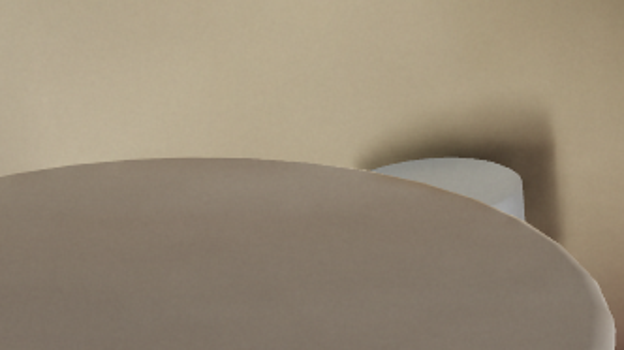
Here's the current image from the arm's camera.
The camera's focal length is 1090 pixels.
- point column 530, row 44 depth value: 0.267 m.
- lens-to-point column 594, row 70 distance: 0.271 m.
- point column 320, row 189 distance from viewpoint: 0.062 m.
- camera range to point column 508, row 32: 0.266 m.
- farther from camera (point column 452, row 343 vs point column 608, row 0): Point column 608, row 0.
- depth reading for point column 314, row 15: 0.260 m.
